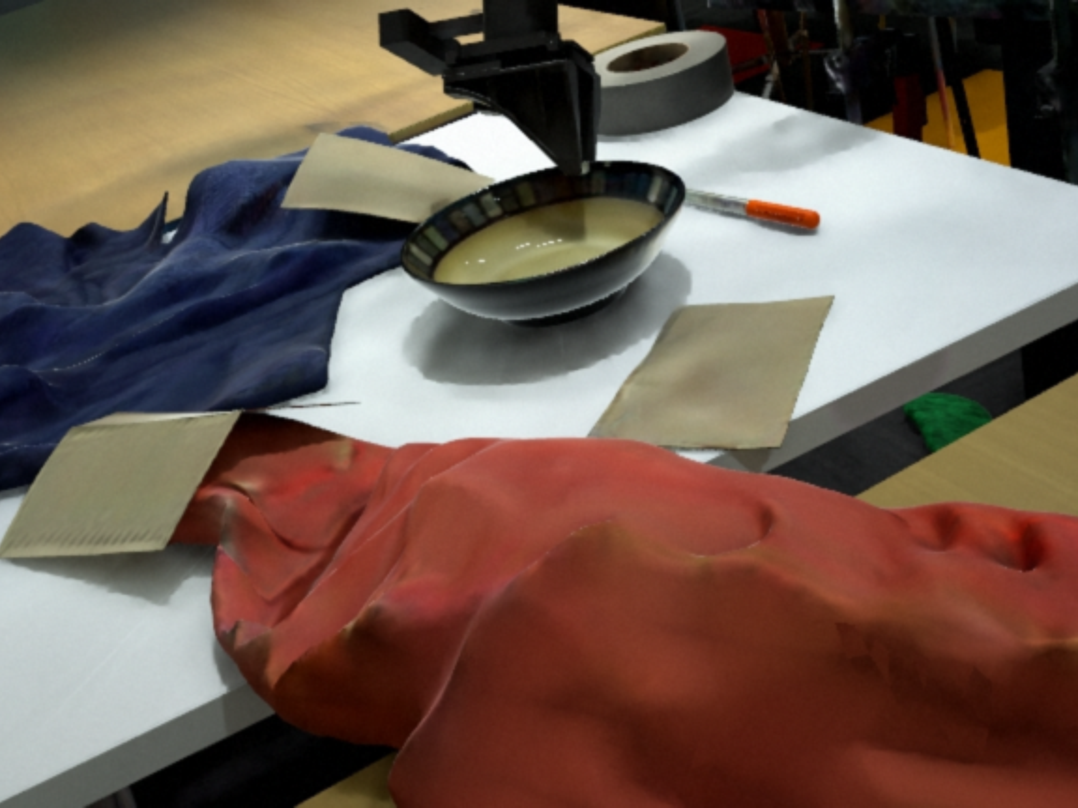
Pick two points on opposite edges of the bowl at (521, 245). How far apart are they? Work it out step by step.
Physical span: about 17.6 cm
Opposite edges: (415, 280), (678, 215)
Span in pixels = sqrt((678 - 415)^2 + (280 - 215)^2) = 271 px
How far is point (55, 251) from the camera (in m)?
1.270
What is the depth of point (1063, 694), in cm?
41.0
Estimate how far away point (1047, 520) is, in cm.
47.0
